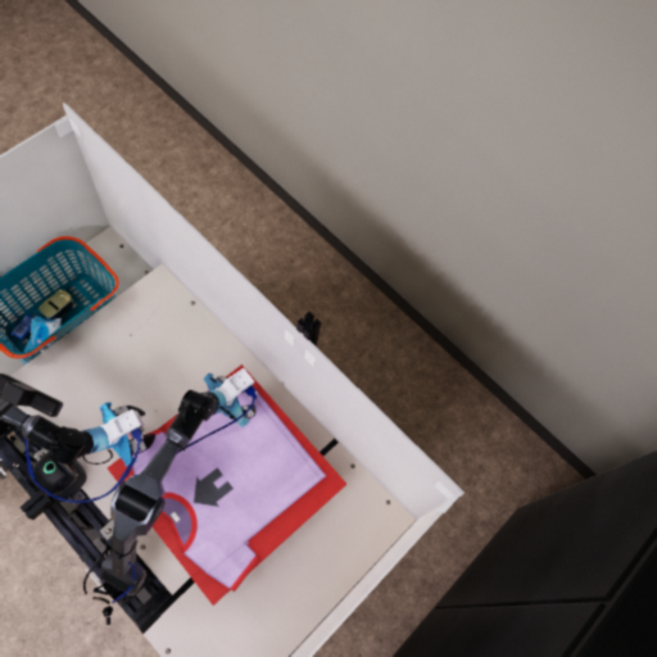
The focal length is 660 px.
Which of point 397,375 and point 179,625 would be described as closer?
point 179,625

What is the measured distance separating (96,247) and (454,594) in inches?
68.02

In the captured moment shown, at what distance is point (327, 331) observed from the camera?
9.555 ft

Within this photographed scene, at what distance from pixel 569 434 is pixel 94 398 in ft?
5.950

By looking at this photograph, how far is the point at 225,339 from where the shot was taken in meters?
1.995

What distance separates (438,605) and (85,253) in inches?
68.27

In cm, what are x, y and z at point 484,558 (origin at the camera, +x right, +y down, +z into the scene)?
(56.2, 83.1, 237.8)

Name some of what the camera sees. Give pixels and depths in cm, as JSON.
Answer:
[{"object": "red board", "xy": [299, 517], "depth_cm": 170.5}, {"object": "teal basket", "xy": [9, 281], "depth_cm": 197.1}, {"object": "gold tin", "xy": [57, 306], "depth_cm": 209.0}]

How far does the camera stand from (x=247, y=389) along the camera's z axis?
164.1cm

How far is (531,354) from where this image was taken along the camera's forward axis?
2468 mm

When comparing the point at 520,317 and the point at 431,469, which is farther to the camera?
the point at 520,317

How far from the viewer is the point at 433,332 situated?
114.54 inches

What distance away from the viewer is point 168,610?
5.525 feet

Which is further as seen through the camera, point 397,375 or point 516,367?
point 397,375

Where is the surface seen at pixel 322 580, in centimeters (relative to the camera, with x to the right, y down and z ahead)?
(-1.5, 66.8, 174.8)

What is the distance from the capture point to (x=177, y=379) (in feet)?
6.333

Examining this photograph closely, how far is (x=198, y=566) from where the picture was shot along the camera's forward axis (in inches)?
64.36

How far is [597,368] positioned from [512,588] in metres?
0.833
